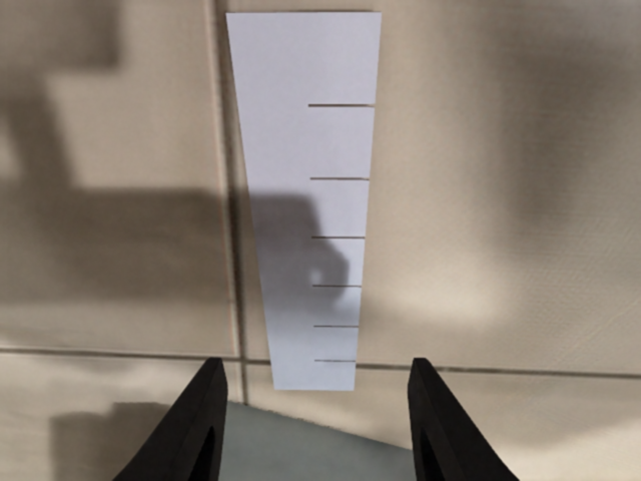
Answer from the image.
distance camera to the spot at (411, 262): 141 mm
the spot at (577, 100) range from camera: 108 mm
measured depth of the spot at (39, 155): 116 mm
distant one of the spot at (64, 461), the spot at (115, 358): the spot at (64, 461)
